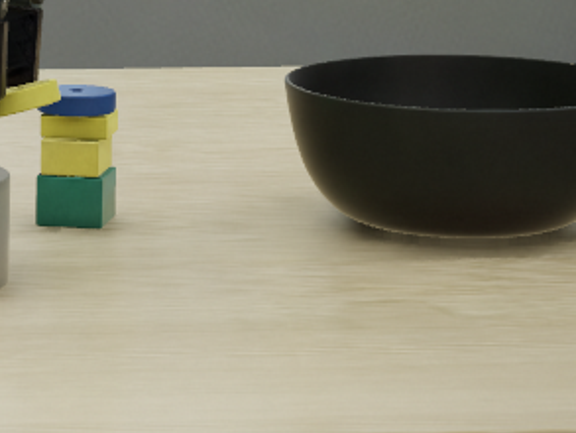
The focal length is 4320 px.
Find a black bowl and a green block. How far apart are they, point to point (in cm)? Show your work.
Black bowl: at (425, 154), depth ≈ 197.9 cm
Green block: at (52, 203), depth ≈ 203.6 cm
Offset across the image ≈ 17.1 cm
Depth offset = 203.6 − 197.9 = 5.7 cm
Distance = √(offset across the image² + depth offset²) = √(17.1² + 5.7²) = 18.0 cm
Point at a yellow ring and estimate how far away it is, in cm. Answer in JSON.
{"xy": [48, 95], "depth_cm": 190.8}
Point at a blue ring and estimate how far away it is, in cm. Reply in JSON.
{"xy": [99, 103], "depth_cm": 202.8}
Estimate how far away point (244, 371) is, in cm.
173.9
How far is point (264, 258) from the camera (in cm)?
196.9
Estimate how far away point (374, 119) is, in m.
1.98
